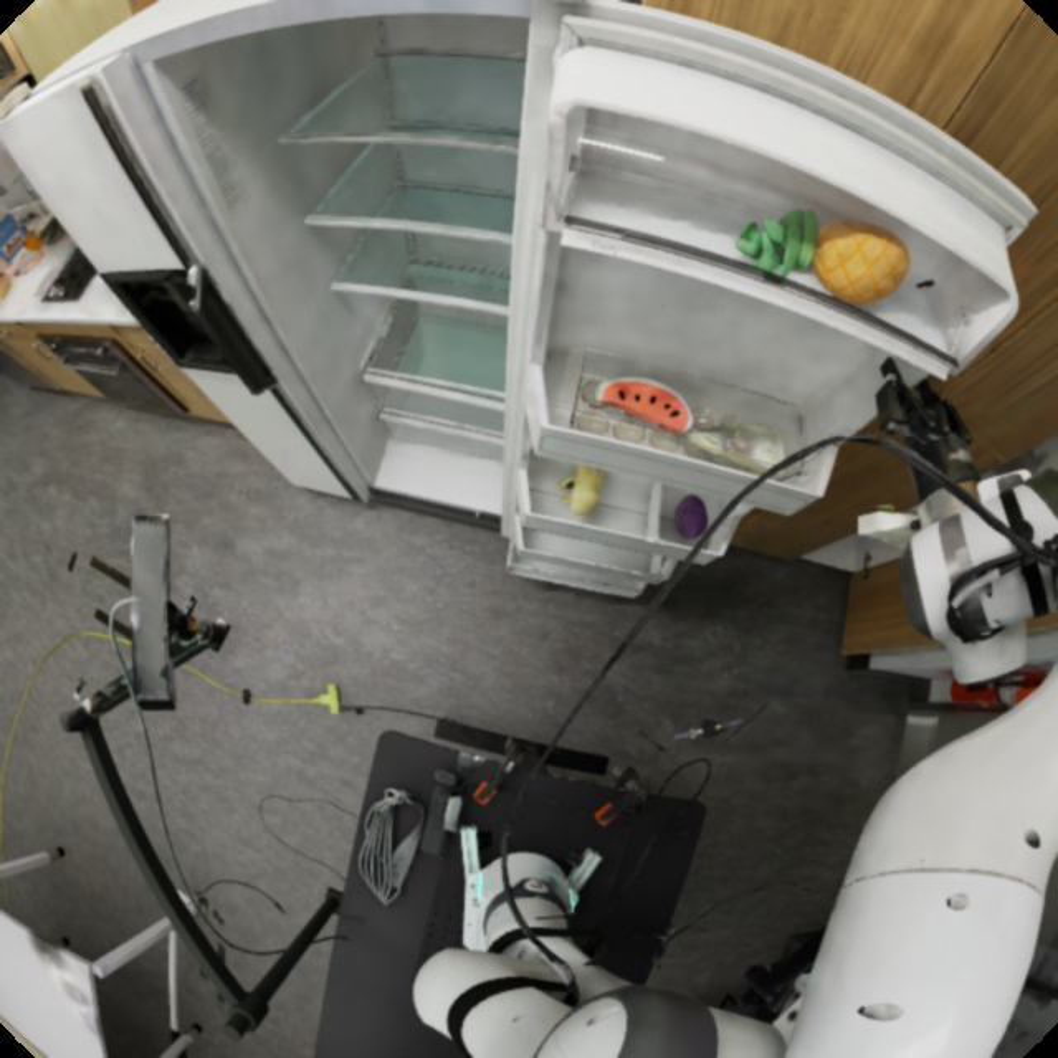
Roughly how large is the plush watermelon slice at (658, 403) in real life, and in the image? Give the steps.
Real span ≈ 12.5 cm
Endpoints: (605, 381), (692, 418)
Span in pixels = √((692 - 605)² + (418 - 381)²) = 95 px
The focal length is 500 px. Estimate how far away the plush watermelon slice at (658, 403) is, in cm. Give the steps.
Depth = focal length · real span / span in pixels = 500 · 12.5 / 95 = 65.8 cm
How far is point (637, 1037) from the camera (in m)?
0.122
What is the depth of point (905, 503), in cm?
110.7
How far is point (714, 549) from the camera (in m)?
0.932
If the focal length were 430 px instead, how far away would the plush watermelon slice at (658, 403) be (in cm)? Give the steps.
Depth = focal length · real span / span in pixels = 430 · 12.5 / 95 = 56.6 cm
